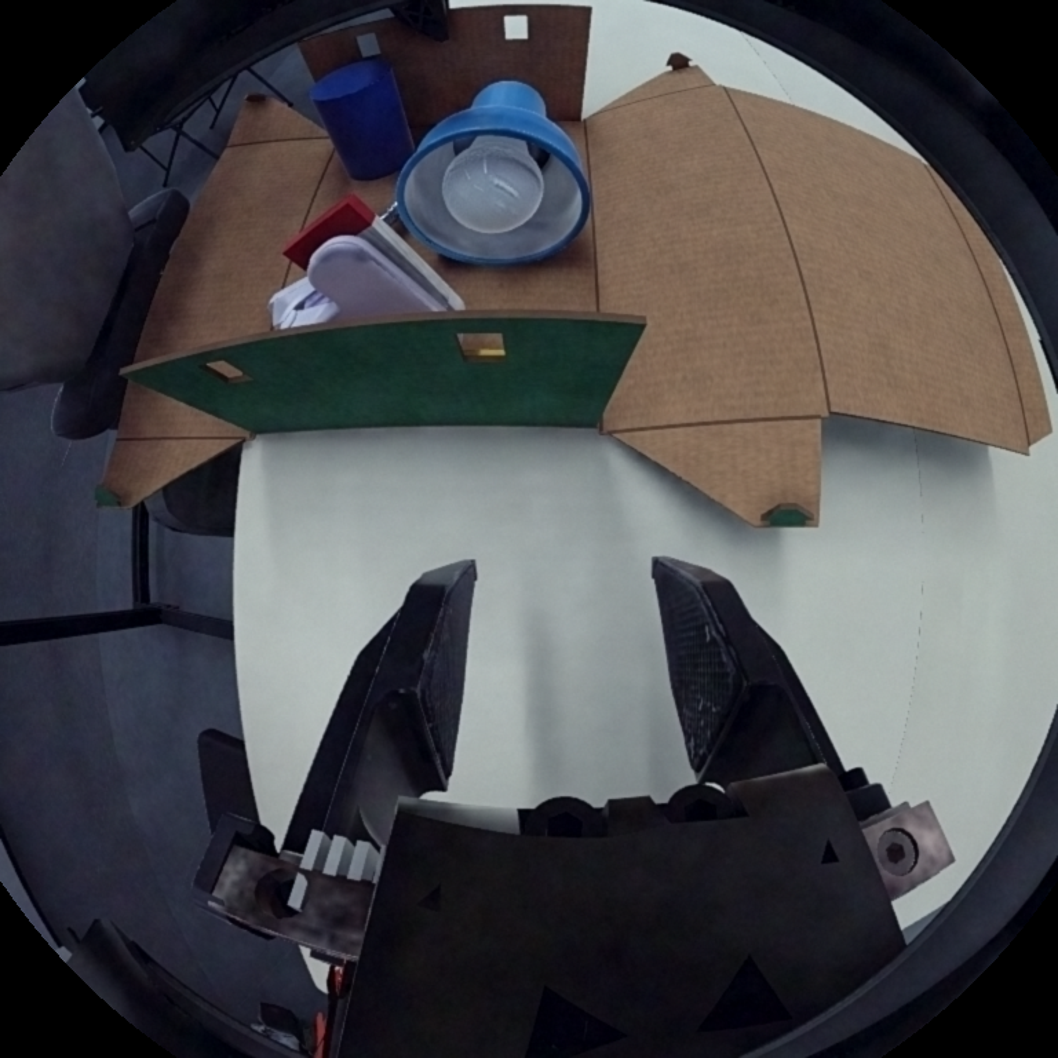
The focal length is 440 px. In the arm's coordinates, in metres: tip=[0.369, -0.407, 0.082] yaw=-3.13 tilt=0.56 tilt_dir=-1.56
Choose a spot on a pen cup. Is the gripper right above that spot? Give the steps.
Pen cup: at (342, 108)
Where the gripper would land: (551, 563)
Error right in the image: about -0.112 m
Error up in the image: about 0.245 m
Image right, in the arm's axes = (cos(yaw), sin(yaw)) = (cos(-3.13), sin(-3.13)) = (-1.000, -0.012)
Image up, in the arm's axes = (-sin(yaw), cos(yaw)) = (0.012, -1.000)
Move = error right * image right + error up * image up = -0.112 * (-1.000, -0.012) + 0.245 * (0.012, -1.000) = (0.115, -0.244) m
Target = tip + move = (0.369, -0.407) + (0.115, -0.244) = (0.484, -0.651) m
Distance to move = sqrt(0.115^2 + (-0.244)^2) = 0.270 m
Lined up (within 0.02 m)? 0.270 >= 0.02, so no
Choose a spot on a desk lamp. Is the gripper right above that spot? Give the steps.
Desk lamp: at (463, 170)
Where the gripper would land: (551, 563)
Error right in the image: about -0.036 m
Error up in the image: about 0.164 m
Image right, in the arm's axes = (cos(yaw), sin(yaw)) = (cos(-3.13), sin(-3.13)) = (-1.000, -0.012)
Image up, in the arm's axes = (-sin(yaw), cos(yaw)) = (0.012, -1.000)
Move = error right * image right + error up * image up = -0.036 * (-1.000, -0.012) + 0.164 * (0.012, -1.000) = (0.038, -0.164) m
Target = tip + move = (0.369, -0.407) + (0.038, -0.164) = (0.407, -0.571) m
Distance to move = sqrt(0.038^2 + (-0.164)^2) = 0.168 m
Lined up (within 0.02 m)? 0.168 >= 0.02, so no
